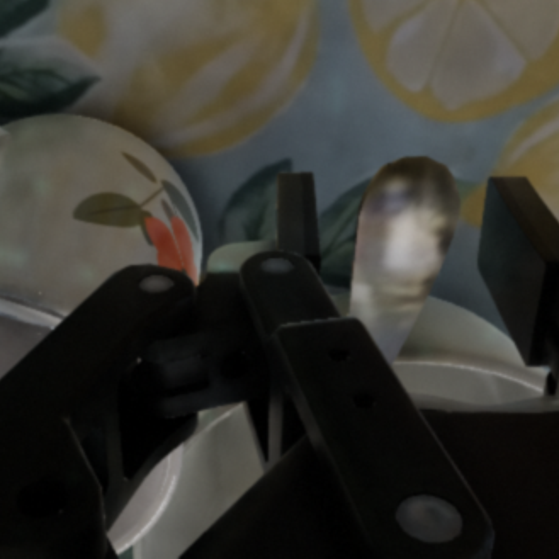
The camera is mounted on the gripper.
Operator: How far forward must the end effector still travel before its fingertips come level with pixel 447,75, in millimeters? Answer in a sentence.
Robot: The fingertips would come level with pixel 447,75 after a forward move of 74 mm.
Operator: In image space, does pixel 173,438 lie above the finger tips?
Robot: No.
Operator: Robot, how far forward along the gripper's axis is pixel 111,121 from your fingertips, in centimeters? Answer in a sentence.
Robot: The remaining forward travel before the fingers are even with pixel 111,121 is 7.6 cm.
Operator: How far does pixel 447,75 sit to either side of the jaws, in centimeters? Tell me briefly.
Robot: Measured left/right from the fingertips, pixel 447,75 sits 2.5 cm right.
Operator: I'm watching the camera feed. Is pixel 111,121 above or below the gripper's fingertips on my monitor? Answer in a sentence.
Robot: In the image, pixel 111,121 is above the gripper's fingertips.
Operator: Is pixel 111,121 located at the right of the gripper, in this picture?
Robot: No
